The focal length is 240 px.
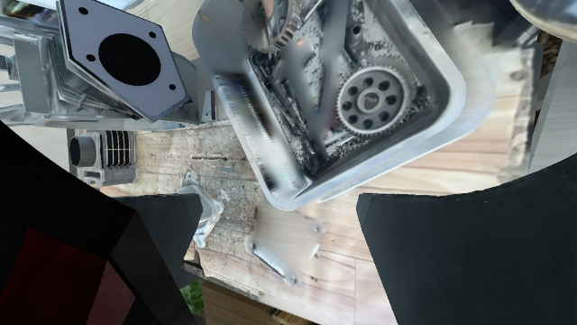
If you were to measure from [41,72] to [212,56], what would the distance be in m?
0.182

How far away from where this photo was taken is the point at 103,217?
0.015 m

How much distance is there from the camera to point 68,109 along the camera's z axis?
10.53 inches

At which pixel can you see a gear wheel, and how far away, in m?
(347,106), 0.244 m

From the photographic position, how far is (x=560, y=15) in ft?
0.527

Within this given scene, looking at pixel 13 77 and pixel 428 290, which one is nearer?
pixel 428 290

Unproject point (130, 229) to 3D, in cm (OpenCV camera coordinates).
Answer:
(-1.0, 0.4, 1.5)

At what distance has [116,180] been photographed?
0.476 meters

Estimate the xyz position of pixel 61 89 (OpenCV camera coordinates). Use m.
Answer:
(-0.241, -0.077, 0.252)

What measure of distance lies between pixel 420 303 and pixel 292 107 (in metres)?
0.251

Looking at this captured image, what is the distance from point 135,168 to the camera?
497 millimetres

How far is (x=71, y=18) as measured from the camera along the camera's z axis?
21.7cm

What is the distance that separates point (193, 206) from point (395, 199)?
89mm

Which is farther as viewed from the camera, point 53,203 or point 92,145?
point 92,145

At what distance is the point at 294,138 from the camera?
0.295 meters

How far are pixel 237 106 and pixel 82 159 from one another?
1.155ft

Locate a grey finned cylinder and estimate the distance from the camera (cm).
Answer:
[104,162], 45.8 cm

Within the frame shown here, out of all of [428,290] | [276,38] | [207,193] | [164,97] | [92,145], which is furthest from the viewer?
[92,145]

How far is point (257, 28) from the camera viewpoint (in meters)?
0.299
